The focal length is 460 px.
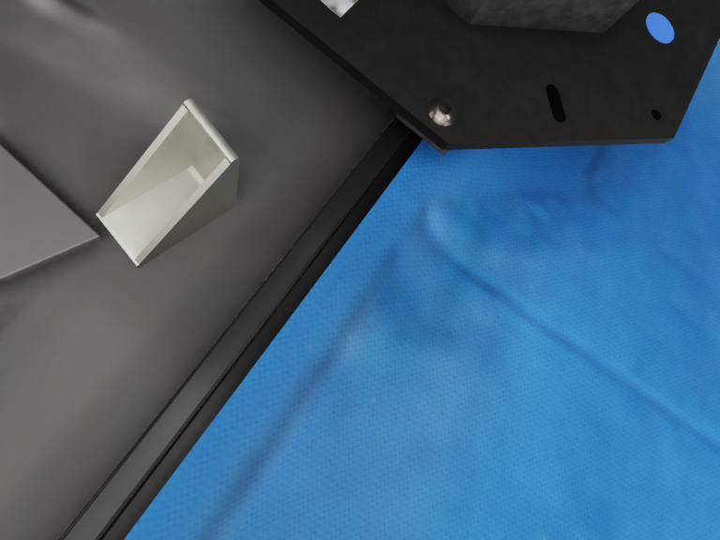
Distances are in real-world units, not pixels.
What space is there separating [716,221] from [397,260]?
0.554 ft

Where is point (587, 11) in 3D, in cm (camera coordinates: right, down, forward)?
(7.0, -8.0, 14.4)

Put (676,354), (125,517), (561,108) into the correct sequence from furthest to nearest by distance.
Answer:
(676,354), (561,108), (125,517)

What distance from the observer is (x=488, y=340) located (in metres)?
0.168

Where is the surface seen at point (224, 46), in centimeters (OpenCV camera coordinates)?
(-4.9, -8.1, 16.8)

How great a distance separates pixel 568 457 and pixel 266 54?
0.600 ft

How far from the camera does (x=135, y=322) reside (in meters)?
0.138

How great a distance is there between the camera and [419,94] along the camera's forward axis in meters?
0.128

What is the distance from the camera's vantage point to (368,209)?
152 millimetres

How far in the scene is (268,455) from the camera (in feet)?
0.413

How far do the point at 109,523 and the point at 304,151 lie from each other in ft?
0.405

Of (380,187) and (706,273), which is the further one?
(706,273)

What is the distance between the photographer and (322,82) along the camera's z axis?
17.6 cm

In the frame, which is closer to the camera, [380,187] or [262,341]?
[262,341]

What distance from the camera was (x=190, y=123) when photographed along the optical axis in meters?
0.126

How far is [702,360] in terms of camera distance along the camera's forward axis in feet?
0.638

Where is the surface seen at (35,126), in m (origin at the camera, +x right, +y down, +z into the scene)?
(-0.100, -0.044, 0.143)

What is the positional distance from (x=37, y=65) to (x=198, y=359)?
107mm

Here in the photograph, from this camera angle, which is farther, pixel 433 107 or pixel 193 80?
pixel 193 80

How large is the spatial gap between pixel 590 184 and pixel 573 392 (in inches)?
3.50

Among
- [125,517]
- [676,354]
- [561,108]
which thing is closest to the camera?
[125,517]

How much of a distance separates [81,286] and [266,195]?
6.3cm

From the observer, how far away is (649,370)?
18.5 cm
